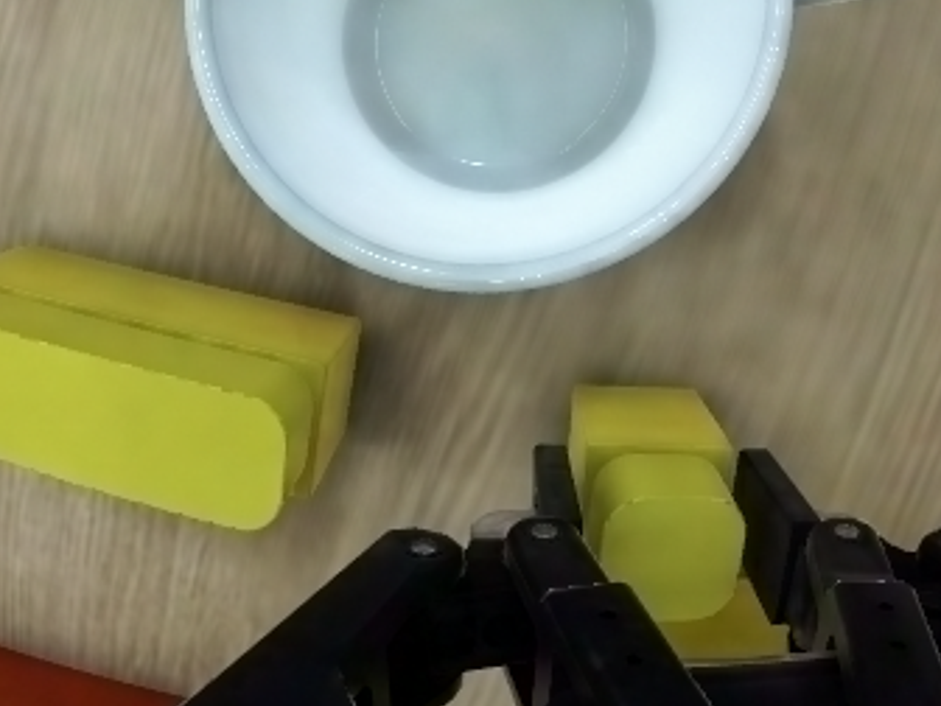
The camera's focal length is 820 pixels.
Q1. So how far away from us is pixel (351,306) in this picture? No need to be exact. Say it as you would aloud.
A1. Eight inches

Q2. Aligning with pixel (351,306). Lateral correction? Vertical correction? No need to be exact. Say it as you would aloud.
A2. Left: three inches / up: one inch

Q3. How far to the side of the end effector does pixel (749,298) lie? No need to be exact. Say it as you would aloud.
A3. Right: one inch

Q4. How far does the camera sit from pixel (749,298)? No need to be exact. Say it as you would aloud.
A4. Eight inches

